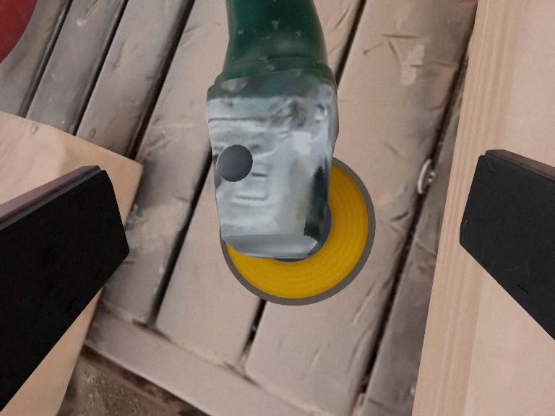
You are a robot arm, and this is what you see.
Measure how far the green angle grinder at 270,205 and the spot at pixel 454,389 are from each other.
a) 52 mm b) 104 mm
b
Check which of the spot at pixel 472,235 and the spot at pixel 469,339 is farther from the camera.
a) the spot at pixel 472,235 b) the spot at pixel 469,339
b
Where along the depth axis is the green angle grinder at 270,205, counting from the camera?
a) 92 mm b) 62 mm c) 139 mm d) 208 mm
c
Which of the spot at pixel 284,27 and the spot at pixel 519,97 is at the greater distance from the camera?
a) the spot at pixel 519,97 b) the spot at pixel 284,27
b
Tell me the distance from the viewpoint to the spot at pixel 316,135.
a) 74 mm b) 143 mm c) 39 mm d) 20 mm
b
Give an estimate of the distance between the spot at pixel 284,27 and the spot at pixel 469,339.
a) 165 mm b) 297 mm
a
